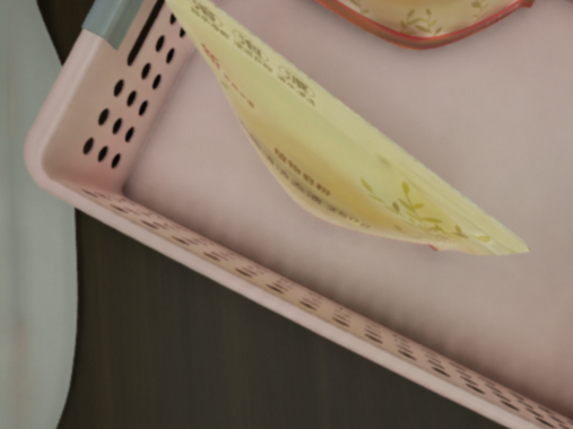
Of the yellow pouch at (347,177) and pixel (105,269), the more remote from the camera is pixel (105,269).
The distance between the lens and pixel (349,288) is 334 millimetres.
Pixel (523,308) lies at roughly 325 millimetres from the camera.
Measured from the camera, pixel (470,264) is 330 millimetres away.
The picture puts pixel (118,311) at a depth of 345 millimetres.
